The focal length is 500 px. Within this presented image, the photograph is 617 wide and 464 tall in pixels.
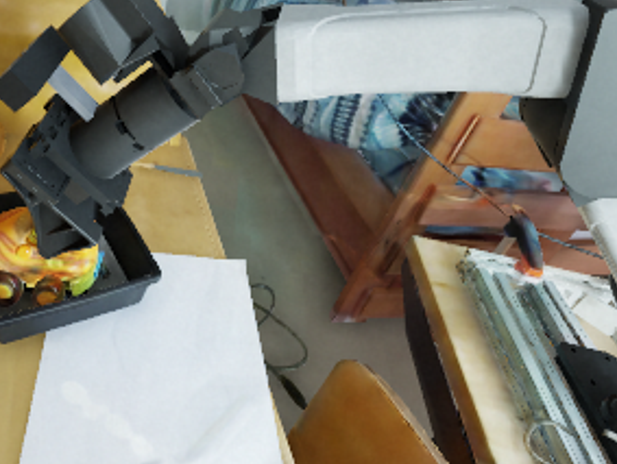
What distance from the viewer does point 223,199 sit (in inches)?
78.88

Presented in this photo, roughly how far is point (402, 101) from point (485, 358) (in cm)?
108.0

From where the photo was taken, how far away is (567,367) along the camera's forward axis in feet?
2.087

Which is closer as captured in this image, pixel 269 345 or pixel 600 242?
pixel 600 242

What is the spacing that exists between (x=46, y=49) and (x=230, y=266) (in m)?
0.336

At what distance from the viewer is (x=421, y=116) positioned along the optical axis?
1539 millimetres

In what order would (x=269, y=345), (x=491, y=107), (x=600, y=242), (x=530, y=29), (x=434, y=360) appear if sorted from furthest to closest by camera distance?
(x=269, y=345)
(x=491, y=107)
(x=434, y=360)
(x=600, y=242)
(x=530, y=29)

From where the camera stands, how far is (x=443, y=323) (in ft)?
2.275

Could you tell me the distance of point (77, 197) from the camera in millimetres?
488

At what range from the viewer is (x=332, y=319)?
1.715 metres

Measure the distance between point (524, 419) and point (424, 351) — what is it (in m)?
0.131

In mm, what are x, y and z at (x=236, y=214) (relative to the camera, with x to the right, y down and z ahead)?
(-300, -80, 1961)

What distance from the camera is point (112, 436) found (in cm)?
41.4

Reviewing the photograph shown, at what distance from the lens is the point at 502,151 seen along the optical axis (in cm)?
138.1

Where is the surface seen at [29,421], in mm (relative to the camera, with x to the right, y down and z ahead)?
(-233, 155, 396)

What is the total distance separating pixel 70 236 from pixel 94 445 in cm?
17.3

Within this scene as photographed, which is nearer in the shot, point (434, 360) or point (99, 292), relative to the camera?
point (99, 292)
